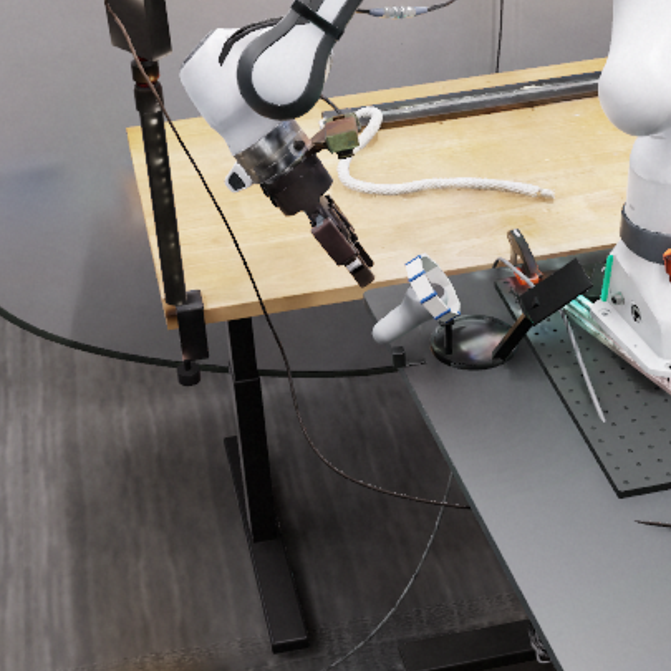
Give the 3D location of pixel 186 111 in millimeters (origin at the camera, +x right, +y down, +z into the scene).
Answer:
(-279, -418, 2676)

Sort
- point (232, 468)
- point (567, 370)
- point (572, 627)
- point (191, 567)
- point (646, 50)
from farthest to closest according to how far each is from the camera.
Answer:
point (232, 468) > point (191, 567) > point (567, 370) > point (646, 50) > point (572, 627)

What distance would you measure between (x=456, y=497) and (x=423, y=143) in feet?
2.42

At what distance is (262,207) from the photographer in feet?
7.26

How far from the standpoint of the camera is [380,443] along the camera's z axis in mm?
2885

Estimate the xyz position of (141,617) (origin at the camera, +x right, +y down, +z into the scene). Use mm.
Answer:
(-344, 500, 2522)

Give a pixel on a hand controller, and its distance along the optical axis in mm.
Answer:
(398,322), 1810 mm

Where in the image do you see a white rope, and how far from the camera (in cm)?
(345, 164), 227.9 cm

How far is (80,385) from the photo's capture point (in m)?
3.10

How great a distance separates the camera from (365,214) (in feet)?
7.15

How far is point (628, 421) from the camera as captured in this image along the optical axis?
5.596 ft

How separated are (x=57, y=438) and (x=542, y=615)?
1.68 metres

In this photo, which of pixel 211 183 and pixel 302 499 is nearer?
pixel 211 183

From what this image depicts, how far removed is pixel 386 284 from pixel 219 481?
3.005 ft

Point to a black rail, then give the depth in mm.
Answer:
(504,100), 2436 mm

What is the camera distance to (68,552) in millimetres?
2670

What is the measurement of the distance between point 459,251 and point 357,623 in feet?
2.48

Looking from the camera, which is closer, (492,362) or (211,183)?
(492,362)

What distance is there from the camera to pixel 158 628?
2497 millimetres

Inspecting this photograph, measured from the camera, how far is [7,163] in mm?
2684
